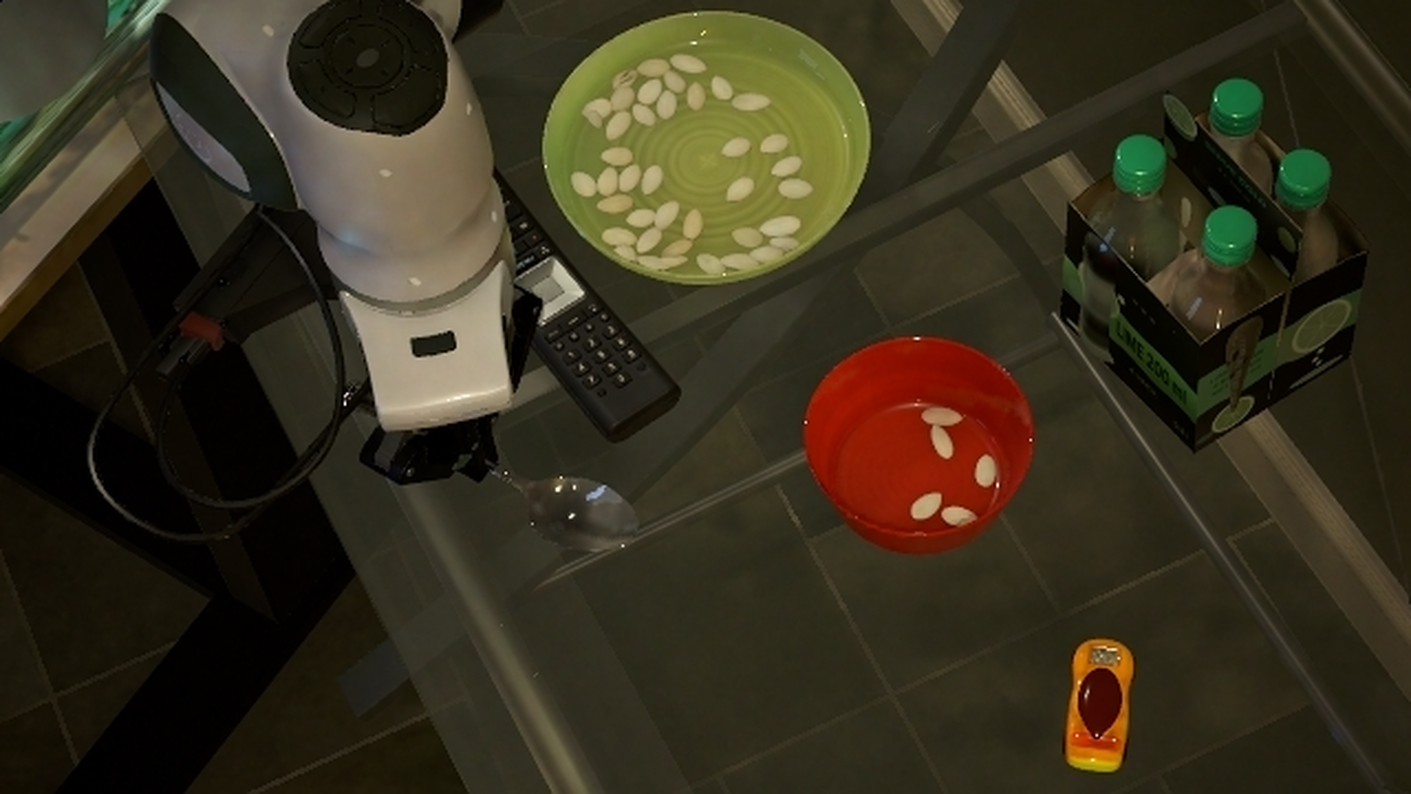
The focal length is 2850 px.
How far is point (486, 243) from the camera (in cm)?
132.0
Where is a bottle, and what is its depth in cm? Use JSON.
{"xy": [1147, 239], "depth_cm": 144.9}
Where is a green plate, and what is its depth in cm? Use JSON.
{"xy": [768, 69], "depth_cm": 165.7}
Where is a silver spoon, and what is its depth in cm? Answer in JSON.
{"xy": [561, 521], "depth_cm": 151.7}
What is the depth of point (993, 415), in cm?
151.5
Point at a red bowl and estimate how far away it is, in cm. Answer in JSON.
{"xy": [858, 402], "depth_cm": 152.5}
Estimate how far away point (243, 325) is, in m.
1.379
